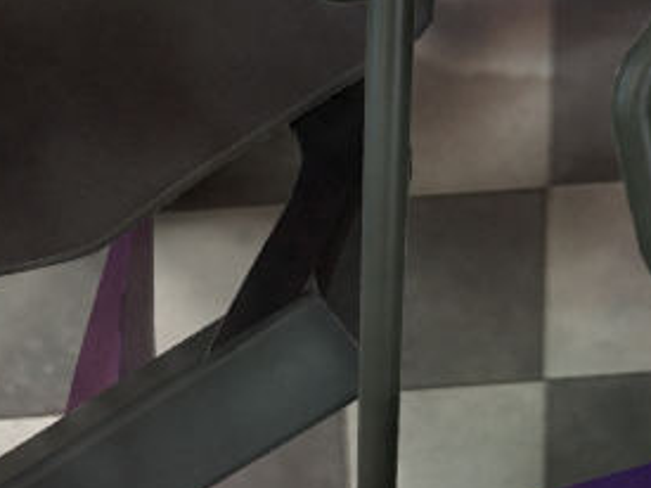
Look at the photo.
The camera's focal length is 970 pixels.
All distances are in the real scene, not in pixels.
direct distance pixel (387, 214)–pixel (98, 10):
433 mm
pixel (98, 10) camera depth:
524 mm
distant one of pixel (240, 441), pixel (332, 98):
pixel (332, 98)
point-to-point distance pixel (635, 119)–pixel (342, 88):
405 mm
